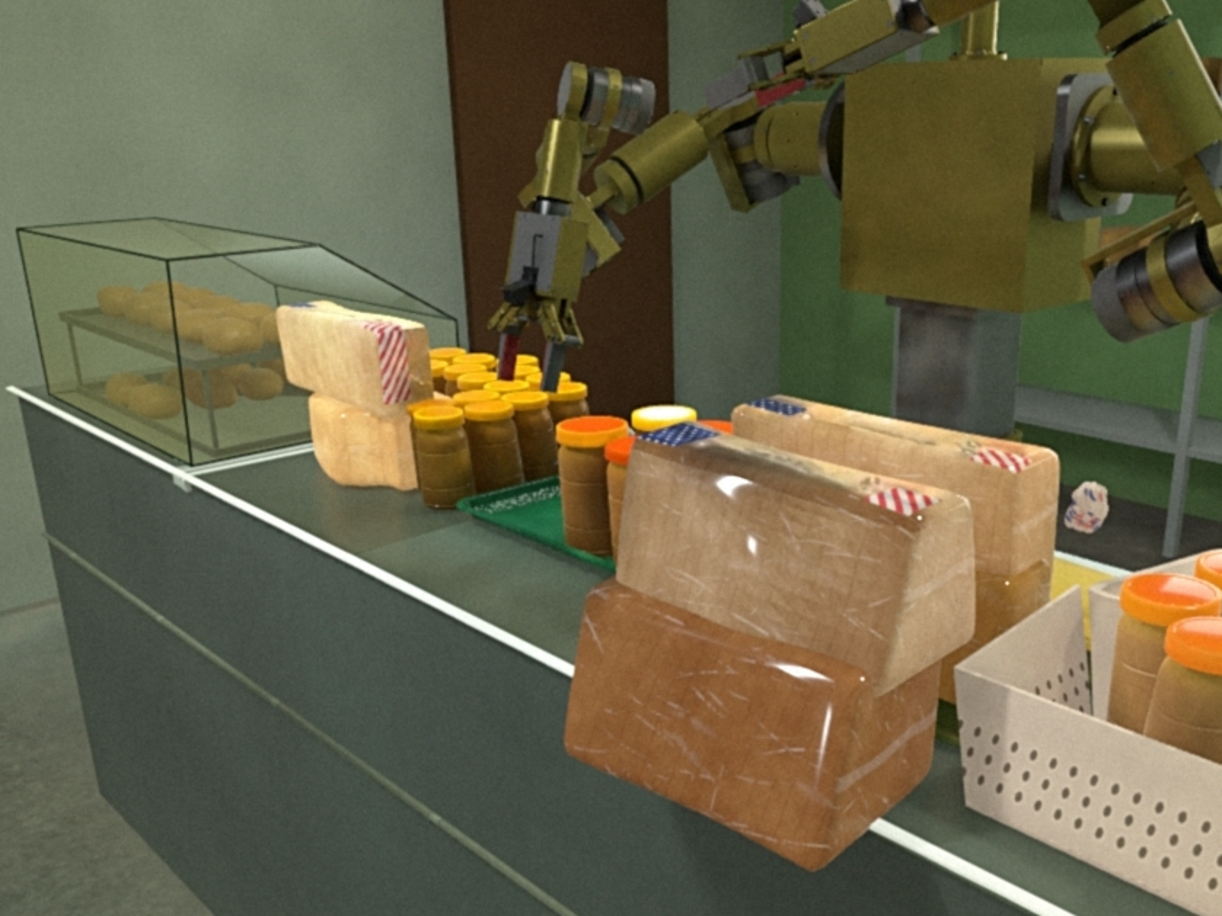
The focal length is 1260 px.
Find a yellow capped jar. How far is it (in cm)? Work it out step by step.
Pixel: (444, 453)
Opposite edges: (441, 429), (450, 510)
Size in the image = √((450 − 441)² + (510 − 429)²) = 81 px
Real size ≈ 9.7 cm
Distance = focal length × real size / size in the image = 1260 × 9.7 / 81 = 150.9 cm
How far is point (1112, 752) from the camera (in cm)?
80.6
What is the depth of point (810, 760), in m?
0.829
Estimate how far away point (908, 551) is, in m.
0.857
